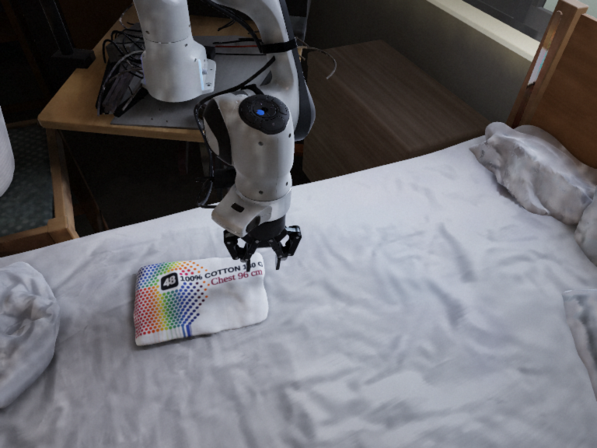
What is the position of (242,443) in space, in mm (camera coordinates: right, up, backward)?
(-85, -337, -650)

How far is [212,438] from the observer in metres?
0.655

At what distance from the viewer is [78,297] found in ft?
2.655

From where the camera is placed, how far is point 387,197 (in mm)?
1044

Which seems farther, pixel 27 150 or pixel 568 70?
pixel 27 150

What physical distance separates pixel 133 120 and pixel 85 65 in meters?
0.312

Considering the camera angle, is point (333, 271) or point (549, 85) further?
point (549, 85)

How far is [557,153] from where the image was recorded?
3.525 ft

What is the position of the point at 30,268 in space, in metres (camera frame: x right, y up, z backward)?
(-0.526, -0.088, -0.832)

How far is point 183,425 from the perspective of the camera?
667 mm

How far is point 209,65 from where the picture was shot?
3.768 feet

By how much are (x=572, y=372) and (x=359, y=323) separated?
38.4 centimetres

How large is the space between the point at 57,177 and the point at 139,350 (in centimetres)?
59.9

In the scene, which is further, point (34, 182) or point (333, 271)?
point (34, 182)

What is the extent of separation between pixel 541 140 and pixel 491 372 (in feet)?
2.248

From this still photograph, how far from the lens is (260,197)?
24.68 inches

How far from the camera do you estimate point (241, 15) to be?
141.9cm
